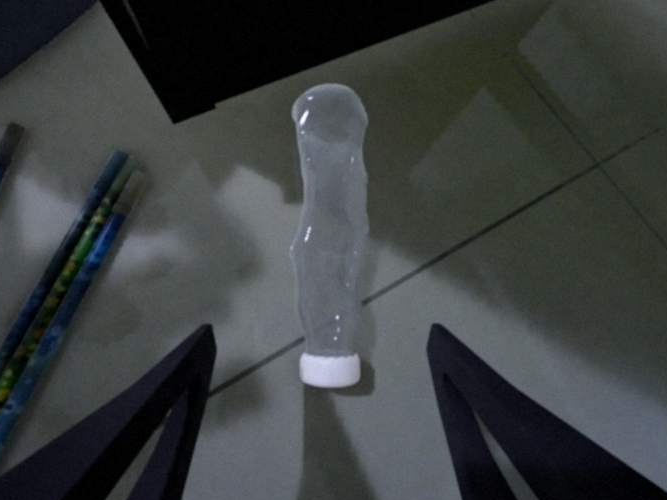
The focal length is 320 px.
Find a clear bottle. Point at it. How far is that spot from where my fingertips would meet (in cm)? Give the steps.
Where the fingertips would meet: at (321, 338), depth ≈ 11.1 cm
Clear bottle: at (330, 183), depth ≈ 16.4 cm
Forward = object depth - fingertip depth = 16.4 - 11.1 = 5.3 cm
Right of the fingertips ≈ 0.5 cm
Down from the fingertips ≈ -5.8 cm
Total distance = √(forward² + right² + down²) = √(5.3² + 0.5² + (-5.8)²) = 7.9 cm
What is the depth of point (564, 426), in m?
0.06
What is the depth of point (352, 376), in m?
0.15
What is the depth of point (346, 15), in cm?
20.0
